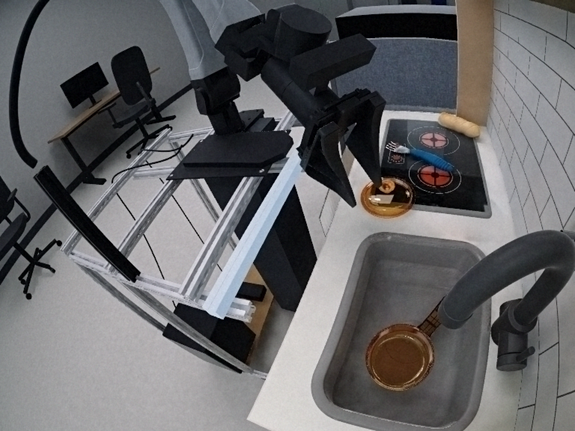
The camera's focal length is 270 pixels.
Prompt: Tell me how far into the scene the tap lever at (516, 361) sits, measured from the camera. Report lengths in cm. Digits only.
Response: 15.9

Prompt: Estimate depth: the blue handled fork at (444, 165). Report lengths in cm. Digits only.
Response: 39.7

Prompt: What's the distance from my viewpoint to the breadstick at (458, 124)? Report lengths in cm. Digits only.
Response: 45.6

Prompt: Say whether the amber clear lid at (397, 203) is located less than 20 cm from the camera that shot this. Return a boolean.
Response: false

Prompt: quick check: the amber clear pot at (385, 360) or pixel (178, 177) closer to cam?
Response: amber clear pot at (385, 360)

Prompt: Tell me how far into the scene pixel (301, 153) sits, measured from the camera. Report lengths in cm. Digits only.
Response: 33.5

